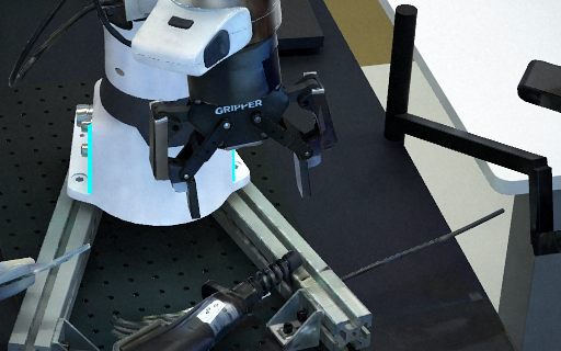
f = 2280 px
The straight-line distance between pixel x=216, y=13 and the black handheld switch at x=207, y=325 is 0.5 meters.
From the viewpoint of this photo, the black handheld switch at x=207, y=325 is 2.1 meters away.
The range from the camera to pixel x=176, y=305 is 2.2 meters.
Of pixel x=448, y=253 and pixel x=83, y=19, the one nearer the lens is pixel x=448, y=253.
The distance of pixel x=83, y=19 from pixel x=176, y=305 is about 0.6 meters.
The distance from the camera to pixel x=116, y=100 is 2.2 meters.
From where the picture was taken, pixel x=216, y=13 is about 1.8 meters away.
